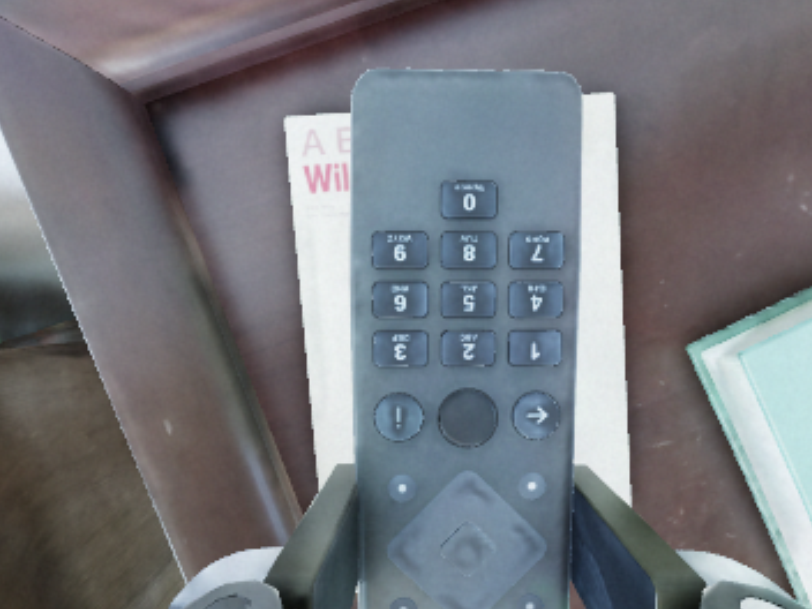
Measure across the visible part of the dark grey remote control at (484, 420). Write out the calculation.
Real size ≈ 4.4 cm
Endpoints: (353, 418), (574, 422)
Size in pixels = √((574 - 353)² + (422 - 418)²) = 221 px
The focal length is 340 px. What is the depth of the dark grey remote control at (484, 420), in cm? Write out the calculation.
Depth = focal length × real size / size in pixels = 340 × 4.4 / 221 = 6.8 cm
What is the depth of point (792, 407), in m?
0.116
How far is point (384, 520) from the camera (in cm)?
6.8
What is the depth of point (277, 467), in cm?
13.7
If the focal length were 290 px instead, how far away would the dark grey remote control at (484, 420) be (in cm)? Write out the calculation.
Depth = focal length × real size / size in pixels = 290 × 4.4 / 221 = 5.8 cm
